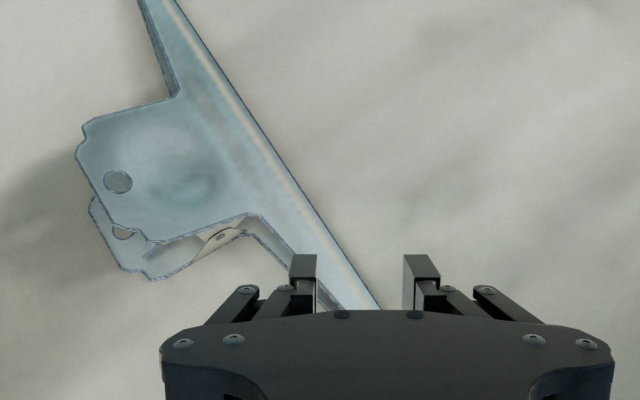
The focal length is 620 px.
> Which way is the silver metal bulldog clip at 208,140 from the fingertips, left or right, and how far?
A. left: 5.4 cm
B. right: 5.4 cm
A.
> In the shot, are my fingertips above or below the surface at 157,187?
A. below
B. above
A.
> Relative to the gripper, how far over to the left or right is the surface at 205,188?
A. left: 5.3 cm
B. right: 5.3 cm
A.
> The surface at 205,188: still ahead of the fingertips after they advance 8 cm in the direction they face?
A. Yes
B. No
B.
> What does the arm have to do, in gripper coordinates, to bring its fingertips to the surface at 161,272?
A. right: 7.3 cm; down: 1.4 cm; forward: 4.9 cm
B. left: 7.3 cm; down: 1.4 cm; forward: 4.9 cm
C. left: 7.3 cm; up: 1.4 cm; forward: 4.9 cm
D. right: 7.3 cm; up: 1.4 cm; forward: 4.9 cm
B.
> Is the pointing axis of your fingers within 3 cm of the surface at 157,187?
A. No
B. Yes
A.
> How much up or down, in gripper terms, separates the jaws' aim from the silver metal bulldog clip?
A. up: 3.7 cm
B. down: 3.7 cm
A.
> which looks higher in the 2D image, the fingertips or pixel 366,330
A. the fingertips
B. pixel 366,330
A.
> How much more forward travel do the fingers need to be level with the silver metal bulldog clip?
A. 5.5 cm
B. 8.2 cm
A.
